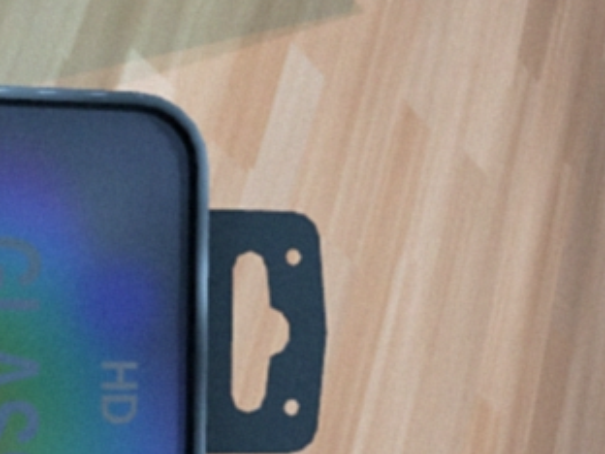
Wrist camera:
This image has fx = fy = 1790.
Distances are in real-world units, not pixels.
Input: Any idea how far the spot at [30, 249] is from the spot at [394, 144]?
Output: 1.87 m
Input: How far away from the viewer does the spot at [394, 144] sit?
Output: 2.07 m
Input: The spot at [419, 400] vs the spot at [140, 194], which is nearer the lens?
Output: the spot at [140, 194]
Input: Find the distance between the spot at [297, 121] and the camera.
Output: 1.92 m
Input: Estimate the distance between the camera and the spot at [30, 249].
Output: 0.20 m
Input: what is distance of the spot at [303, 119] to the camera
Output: 1.93 m
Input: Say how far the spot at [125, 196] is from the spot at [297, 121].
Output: 1.72 m
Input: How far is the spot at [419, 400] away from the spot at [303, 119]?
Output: 0.36 m
